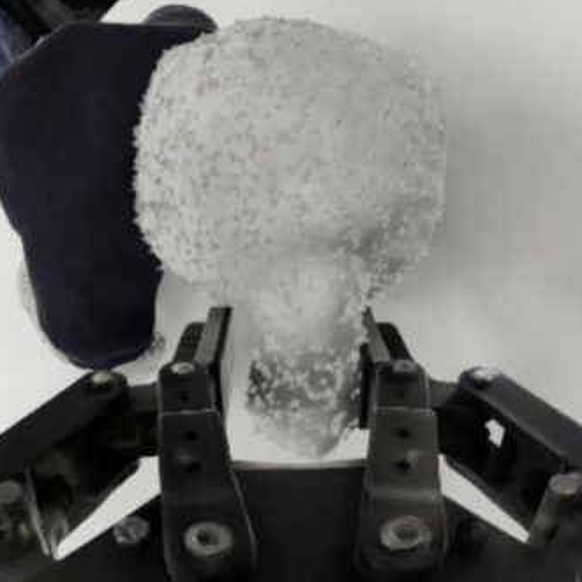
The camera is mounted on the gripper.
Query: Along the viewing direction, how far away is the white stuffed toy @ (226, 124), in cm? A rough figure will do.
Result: approx. 13 cm
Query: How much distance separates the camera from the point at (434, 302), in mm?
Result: approx. 199 mm
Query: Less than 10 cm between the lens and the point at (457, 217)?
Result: no
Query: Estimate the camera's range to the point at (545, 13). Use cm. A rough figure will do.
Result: approx. 20 cm
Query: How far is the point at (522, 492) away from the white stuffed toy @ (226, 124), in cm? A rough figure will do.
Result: approx. 11 cm
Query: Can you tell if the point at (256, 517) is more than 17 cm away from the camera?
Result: no
